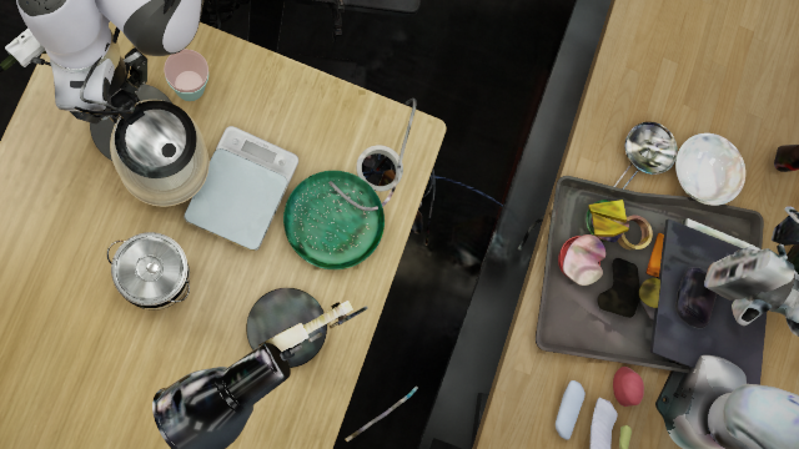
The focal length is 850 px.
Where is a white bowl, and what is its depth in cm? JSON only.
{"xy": [703, 164], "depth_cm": 186.9}
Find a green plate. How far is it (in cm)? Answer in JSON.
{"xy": [332, 233], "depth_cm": 161.1}
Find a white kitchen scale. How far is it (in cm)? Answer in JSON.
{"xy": [236, 167], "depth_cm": 157.6}
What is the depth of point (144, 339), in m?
1.521
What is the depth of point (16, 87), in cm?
227.6
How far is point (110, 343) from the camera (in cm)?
151.0
